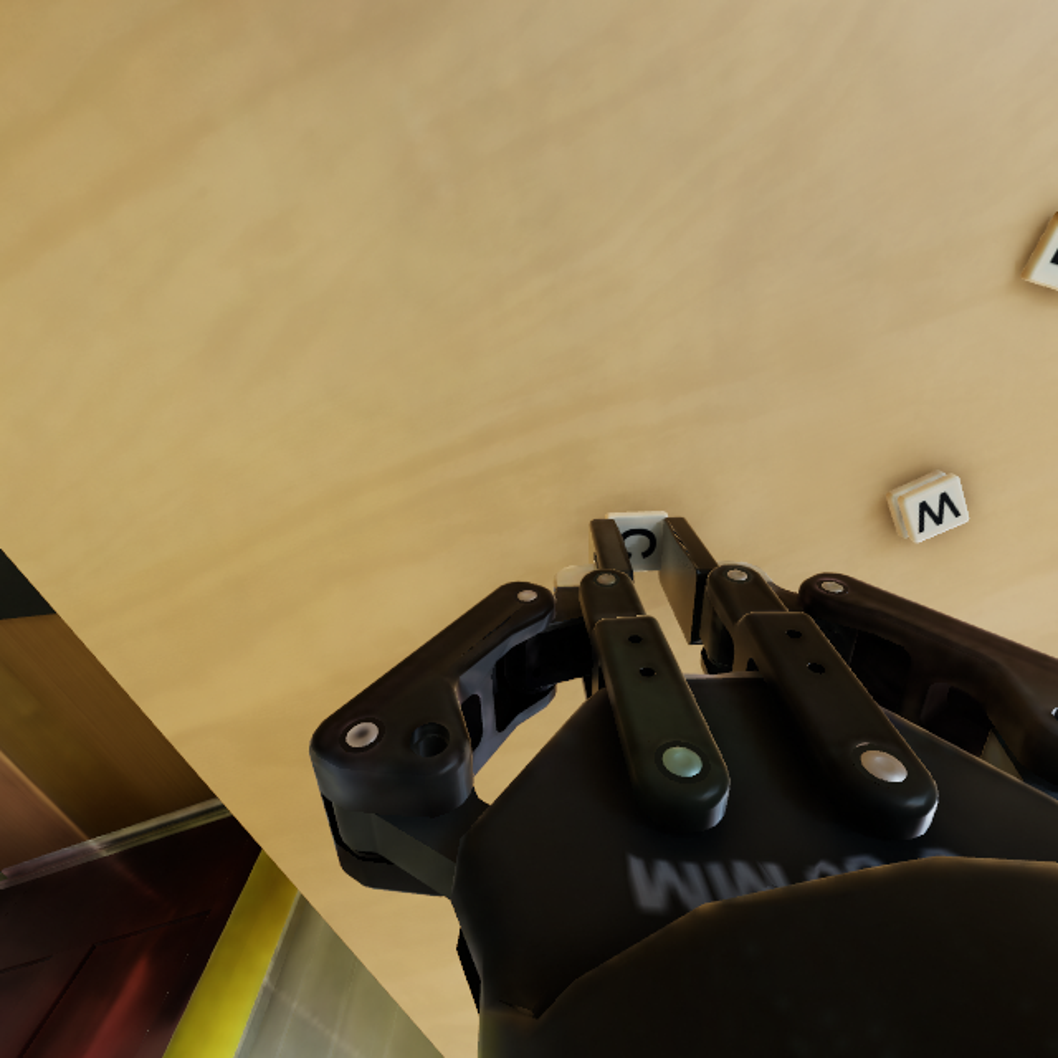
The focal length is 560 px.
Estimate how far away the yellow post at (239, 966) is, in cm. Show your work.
Real span ≈ 6.2 cm
Endpoints: (211, 953), (264, 978)
Span in pixels = √((264 − 211)² + (978 − 953)²) = 59 px
Distance = focal length × real span ÷ span in pixels = 560 × 6.2 ÷ 59 = 58.8 cm
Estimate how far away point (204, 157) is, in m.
0.156
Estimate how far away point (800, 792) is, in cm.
7.4
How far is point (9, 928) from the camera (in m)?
1.215
